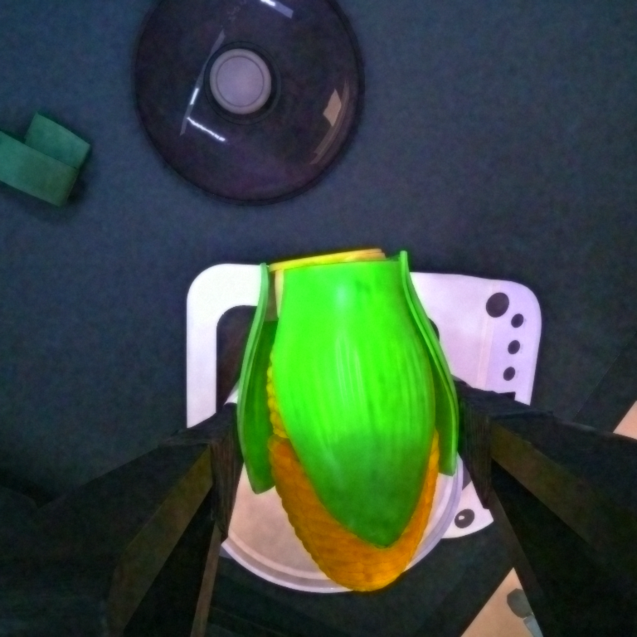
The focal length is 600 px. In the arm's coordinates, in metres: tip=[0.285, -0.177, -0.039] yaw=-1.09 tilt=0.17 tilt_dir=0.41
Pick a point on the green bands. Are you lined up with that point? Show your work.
Green bands: pixel (36, 165)
Spot straight below the gripper: (342, 397)
Offset right in the picture: about -0.129 m
Offset up in the picture: about 0.062 m
Picture right, in the arm's axes = (cos(yaw), sin(yaw)) = (cos(-1.09), sin(-1.09)) = (0.462, -0.887)
Picture up, in the arm's axes = (-sin(yaw), cos(yaw)) = (0.887, 0.462)
Move = offset right * picture right + offset up * picture up = -0.129 * (0.462, -0.887) + 0.062 * (0.887, 0.462) = (-0.005, 0.143) m
Target = tip + move = (0.285, -0.177) + (-0.005, 0.143) = (0.280, -0.034) m
Length of the move = sqrt((-0.005)^2 + 0.143^2) = 0.143 m
Lined up (within 0.02 m)? 0.143 >= 0.02, so no
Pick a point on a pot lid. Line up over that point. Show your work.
Pot lid: pixel (262, 125)
Spot straight below the gripper: (342, 397)
Offset right in the picture: about -0.023 m
Offset up in the picture: about 0.072 m
Picture right, in the arm's axes = (cos(yaw), sin(yaw)) = (cos(-1.09), sin(-1.09)) = (0.462, -0.887)
Picture up, in the arm's axes = (-sin(yaw), cos(yaw)) = (0.887, 0.462)
Move = offset right * picture right + offset up * picture up = -0.023 * (0.462, -0.887) + 0.072 * (0.887, 0.462) = (0.053, 0.054) m
Target = tip + move = (0.285, -0.177) + (0.053, 0.054) = (0.338, -0.123) m
Length of the move = sqrt(0.053^2 + 0.054^2) = 0.076 m
Lined up before moving (within 0.02 m)? 0.076 >= 0.02, so no
